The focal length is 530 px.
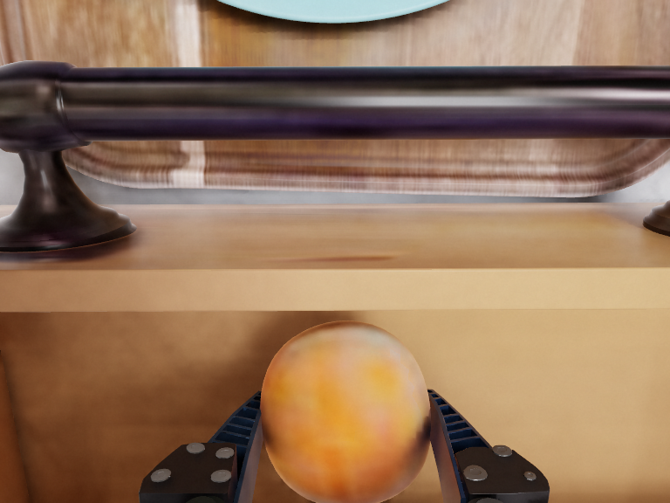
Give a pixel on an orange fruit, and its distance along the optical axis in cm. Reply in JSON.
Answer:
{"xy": [365, 432], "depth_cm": 16.1}

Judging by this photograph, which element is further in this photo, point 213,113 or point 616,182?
point 616,182

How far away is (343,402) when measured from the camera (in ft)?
0.53

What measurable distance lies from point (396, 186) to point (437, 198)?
34 millimetres

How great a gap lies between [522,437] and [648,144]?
0.15 meters

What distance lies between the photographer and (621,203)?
23.3cm

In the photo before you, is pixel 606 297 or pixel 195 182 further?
pixel 195 182

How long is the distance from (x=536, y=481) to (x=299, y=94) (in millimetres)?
124

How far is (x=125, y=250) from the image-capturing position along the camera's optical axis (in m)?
0.16

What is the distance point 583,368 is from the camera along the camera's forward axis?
9.99 inches

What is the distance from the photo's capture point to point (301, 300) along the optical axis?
5.52 inches

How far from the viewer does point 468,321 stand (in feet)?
0.81

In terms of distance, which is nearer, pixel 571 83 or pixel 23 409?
pixel 571 83

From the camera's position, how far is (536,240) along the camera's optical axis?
16.7cm

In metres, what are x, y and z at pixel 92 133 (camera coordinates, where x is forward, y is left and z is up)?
(0.160, 0.074, 0.036)

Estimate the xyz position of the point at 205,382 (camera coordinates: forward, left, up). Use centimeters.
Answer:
(25.6, 6.3, -6.4)

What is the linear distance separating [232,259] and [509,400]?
0.17m

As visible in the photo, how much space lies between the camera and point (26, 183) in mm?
167
